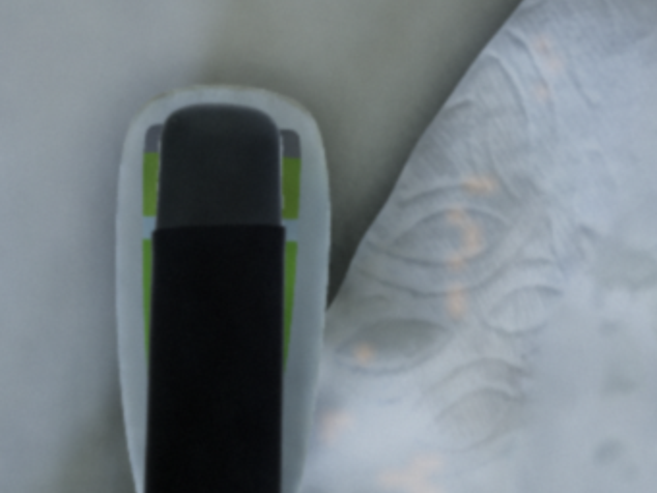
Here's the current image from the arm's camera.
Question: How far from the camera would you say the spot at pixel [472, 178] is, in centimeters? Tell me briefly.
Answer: 17 cm from the camera.

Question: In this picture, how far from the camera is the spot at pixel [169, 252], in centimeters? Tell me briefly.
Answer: Somewhere near 11 cm.

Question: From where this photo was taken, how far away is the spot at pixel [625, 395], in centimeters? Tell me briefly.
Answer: Somewhere near 18 cm.

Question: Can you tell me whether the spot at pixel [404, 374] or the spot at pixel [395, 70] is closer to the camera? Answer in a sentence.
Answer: The spot at pixel [404, 374] is closer.

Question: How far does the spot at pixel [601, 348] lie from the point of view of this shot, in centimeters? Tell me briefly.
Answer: 18 cm from the camera.

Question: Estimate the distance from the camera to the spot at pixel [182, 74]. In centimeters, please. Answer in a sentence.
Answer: It's 18 cm away.

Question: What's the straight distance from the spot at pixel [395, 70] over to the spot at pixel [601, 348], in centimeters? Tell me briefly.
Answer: Straight line: 8 cm.

